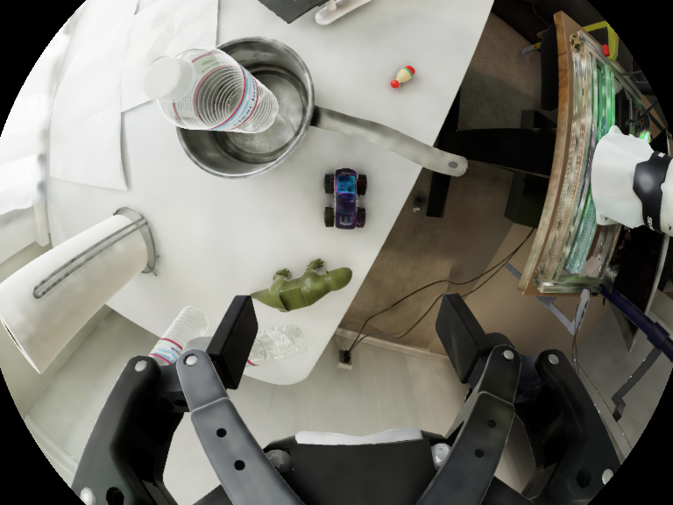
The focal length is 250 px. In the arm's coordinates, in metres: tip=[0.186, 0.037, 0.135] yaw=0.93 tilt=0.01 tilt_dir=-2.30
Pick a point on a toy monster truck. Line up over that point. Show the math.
Toy monster truck: pixel (345, 198)
Going straight down, the gripper lands at: (342, 205)
Gap right in the picture ≈ 0.004 m
Gap up in the picture ≈ 0.008 m
Picture right, in the arm's axes = (cos(yaw), sin(yaw)) = (cos(0.93), sin(0.93)) = (0.598, 0.802)
Picture up, in the arm's axes = (-sin(yaw), cos(yaw)) = (-0.802, 0.598)
Move = gap right × picture right + gap up × picture up = 0.004 × (0.598, 0.802) + 0.008 × (-0.802, 0.598) = (-0.004, 0.008) m
Goal = tip + move = (0.186, 0.037) + (-0.004, 0.008) = (0.182, 0.045) m
Distance to move = √((-0.004)² + 0.008²) = 0.009 m
Lined up before the move (within 0.02 m)? 0.009 < 0.02, so yes
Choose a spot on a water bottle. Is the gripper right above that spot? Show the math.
Water bottle: pixel (228, 85)
Going straight down, the gripper lands at: (342, 205)
Gap right in the picture ≈ -0.073 m
Gap up in the picture ≈ 0.114 m
Picture right, in the arm's axes = (cos(yaw), sin(yaw)) = (cos(0.93), sin(0.93)) = (0.598, 0.802)
Picture up, in the arm's axes = (-sin(yaw), cos(yaw)) = (-0.802, 0.598)
Move = gap right × picture right + gap up × picture up = -0.073 × (0.598, 0.802) + 0.114 × (-0.802, 0.598) = (-0.135, 0.010) m
Goal = tip + move = (0.186, 0.037) + (-0.135, 0.010) = (0.051, 0.047) m
Distance to move = √((-0.135)² + 0.010²) = 0.135 m
Lined up (within 0.02 m)? 0.135 ≥ 0.02, so no
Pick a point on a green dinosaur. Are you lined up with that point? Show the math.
Green dinosaur: pixel (297, 297)
Going straight down, the gripper lands at: (342, 205)
Gap right in the picture ≈ -0.059 m
Gap up in the picture ≈ -0.123 m
Picture right, in the arm's axes = (cos(yaw), sin(yaw)) = (cos(0.93), sin(0.93)) = (0.598, 0.802)
Picture up, in the arm's axes = (-sin(yaw), cos(yaw)) = (-0.802, 0.598)
Move = gap right × picture right + gap up × picture up = -0.059 × (0.598, 0.802) + (-0.123) × (-0.802, 0.598) = (0.063, -0.121) m
Goal = tip + move = (0.186, 0.037) + (0.063, -0.121) = (0.249, -0.084) m
Distance to move = √(0.063² + (-0.121)²) = 0.136 m
Lined up (within 0.02 m)? 0.136 ≥ 0.02, so no
